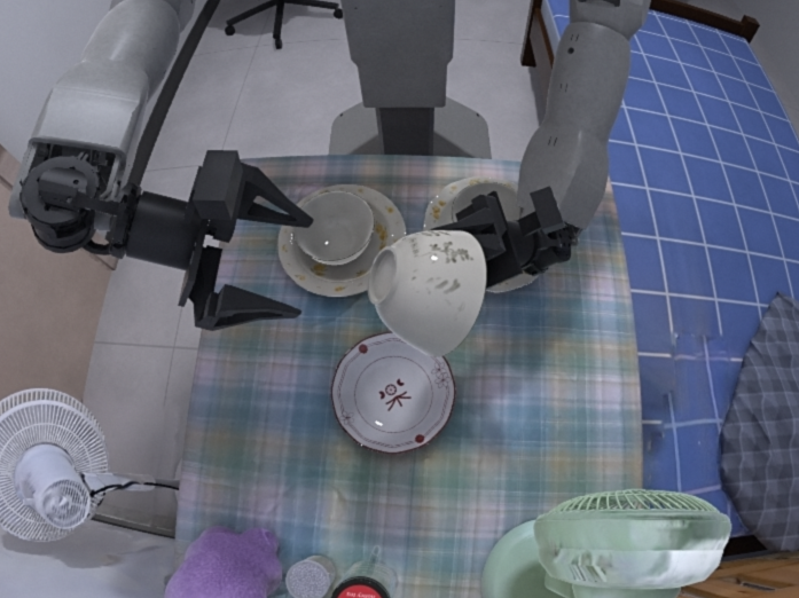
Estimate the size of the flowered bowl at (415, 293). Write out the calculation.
Actual size ≈ 11.8 cm
Edge pixels: (427, 231), (427, 355)
Apparent size = 355 - 231 = 124 px
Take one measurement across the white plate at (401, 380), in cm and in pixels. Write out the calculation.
Actual size ≈ 18.2 cm
Edge pixels: (335, 369), (447, 422)
Apparent size = √((447 - 335)² + (422 - 369)²) = 124 px
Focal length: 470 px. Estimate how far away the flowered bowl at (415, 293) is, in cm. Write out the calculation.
Distance from the camera = focal length × actual size / apparent size = 470 × 11.8 / 124 = 44.7 cm
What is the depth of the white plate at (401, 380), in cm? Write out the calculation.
Distance from the camera = focal length × actual size / apparent size = 470 × 18.2 / 124 = 69.0 cm
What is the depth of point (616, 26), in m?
0.453
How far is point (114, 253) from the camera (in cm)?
34.0
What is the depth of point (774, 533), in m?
0.748
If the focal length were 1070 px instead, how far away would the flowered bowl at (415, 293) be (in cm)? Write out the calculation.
Distance from the camera = focal length × actual size / apparent size = 1070 × 11.8 / 124 = 101.8 cm
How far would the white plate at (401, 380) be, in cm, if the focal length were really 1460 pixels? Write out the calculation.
Distance from the camera = focal length × actual size / apparent size = 1460 × 18.2 / 124 = 214.3 cm
